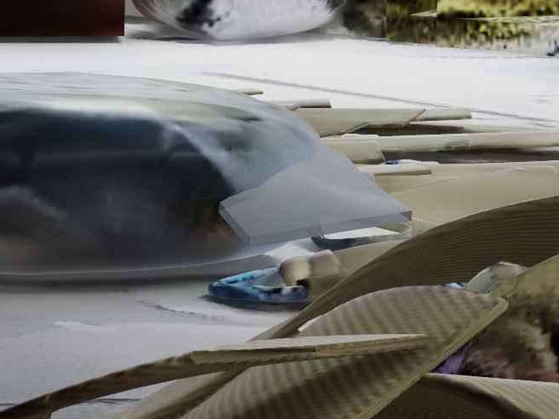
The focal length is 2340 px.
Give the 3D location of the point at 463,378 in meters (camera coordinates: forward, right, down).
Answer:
(0.287, 0.023, 0.021)

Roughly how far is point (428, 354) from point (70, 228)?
0.37 m

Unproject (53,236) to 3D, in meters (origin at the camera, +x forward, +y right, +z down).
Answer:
(0.650, -0.063, 0.007)

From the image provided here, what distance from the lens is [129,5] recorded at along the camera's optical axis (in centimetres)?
229.6

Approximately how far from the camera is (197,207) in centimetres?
66.5

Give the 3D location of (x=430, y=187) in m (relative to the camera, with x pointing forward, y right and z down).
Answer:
(0.809, 0.052, -0.008)

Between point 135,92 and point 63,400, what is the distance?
0.40 m

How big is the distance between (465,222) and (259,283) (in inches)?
10.91

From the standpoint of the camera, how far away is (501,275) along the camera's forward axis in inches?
13.79

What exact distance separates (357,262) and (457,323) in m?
0.35

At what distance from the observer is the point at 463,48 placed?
2.02 meters

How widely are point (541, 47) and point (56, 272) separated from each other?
1306 millimetres

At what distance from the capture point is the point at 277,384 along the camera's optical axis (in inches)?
12.73

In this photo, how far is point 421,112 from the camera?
1.15 m

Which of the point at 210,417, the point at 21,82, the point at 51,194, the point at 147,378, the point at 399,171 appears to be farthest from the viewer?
the point at 399,171

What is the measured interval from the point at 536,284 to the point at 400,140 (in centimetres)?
70.4

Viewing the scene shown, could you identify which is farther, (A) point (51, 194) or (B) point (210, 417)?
(A) point (51, 194)

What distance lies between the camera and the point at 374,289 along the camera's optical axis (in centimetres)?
40.6

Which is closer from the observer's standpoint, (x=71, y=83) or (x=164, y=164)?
(x=164, y=164)

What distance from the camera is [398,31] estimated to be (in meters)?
2.07

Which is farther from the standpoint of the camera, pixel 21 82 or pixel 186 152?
pixel 21 82

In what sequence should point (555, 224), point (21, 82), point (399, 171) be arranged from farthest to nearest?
point (399, 171), point (21, 82), point (555, 224)

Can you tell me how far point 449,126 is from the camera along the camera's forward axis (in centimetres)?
118.9
